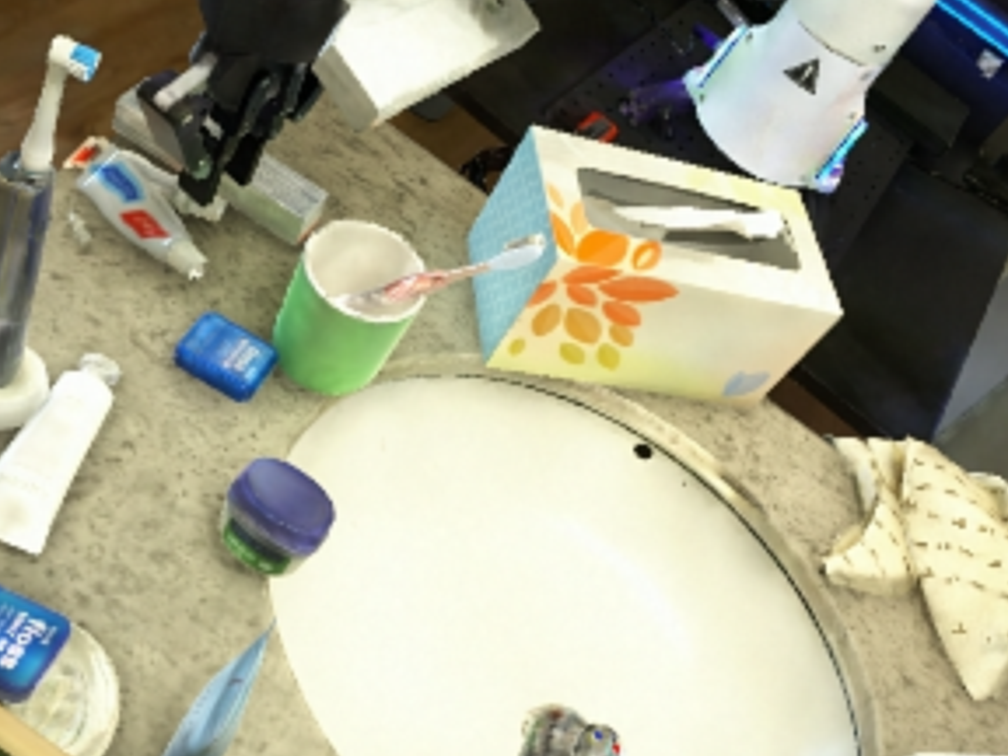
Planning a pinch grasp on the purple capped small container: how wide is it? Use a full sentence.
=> The purple capped small container has a width of 2.3 inches.
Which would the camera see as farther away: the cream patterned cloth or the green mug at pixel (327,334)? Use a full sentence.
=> Between the cream patterned cloth and the green mug at pixel (327,334), the greater distance from the camera belongs to the cream patterned cloth.
